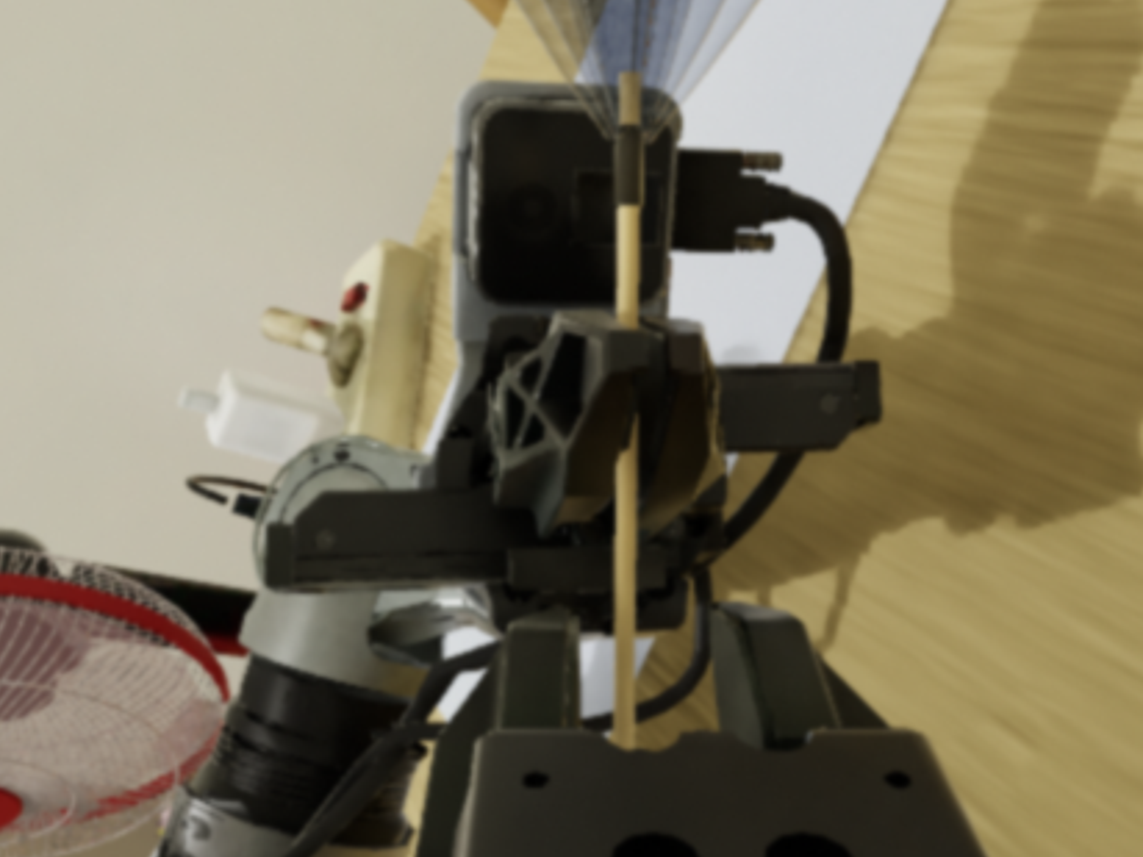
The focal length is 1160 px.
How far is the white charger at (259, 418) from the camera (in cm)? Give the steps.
Physical size ≈ 3.7 cm
Opposite edges: (249, 454), (270, 380)
Size in the image = √((270 - 249)² + (454 - 380)²) = 77 px
Distance from the camera = focal length · physical size / size in the image = 1160 · 3.7 / 77 = 55.7 cm
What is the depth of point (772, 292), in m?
0.371
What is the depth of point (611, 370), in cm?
14.6
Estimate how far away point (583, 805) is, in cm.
8.1
